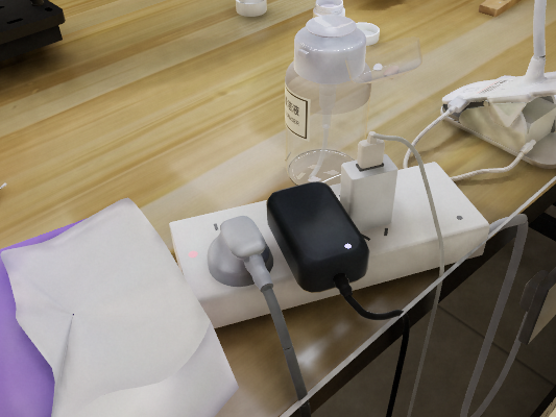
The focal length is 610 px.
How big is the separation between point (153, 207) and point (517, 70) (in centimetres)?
36.4

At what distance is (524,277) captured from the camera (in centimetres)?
135.8

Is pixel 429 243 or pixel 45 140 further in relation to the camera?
pixel 45 140

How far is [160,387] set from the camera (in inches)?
9.41

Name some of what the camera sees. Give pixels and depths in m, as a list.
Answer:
- black power adapter [325,260]: 0.311 m
- white phone charger plug [377,179]: 0.345 m
- white desk lamp [527,105]: 0.467 m
- grey power plug [247,261]: 0.317 m

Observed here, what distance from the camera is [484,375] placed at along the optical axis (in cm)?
117.4

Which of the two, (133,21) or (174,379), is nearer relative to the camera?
(174,379)

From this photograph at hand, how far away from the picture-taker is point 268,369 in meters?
0.332

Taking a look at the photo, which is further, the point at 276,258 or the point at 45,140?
the point at 45,140

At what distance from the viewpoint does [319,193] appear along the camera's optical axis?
0.349m

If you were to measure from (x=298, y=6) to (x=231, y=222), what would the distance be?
433 millimetres

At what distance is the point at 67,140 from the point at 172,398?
1.061 feet

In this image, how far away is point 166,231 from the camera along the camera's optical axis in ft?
1.370

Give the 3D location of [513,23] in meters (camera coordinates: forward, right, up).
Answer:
(0.645, 0.251, 0.197)

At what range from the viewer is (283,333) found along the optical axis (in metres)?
0.302

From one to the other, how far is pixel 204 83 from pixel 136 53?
98mm

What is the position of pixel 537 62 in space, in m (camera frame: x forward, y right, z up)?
(0.438, 0.188, 0.106)

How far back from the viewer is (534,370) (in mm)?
1178
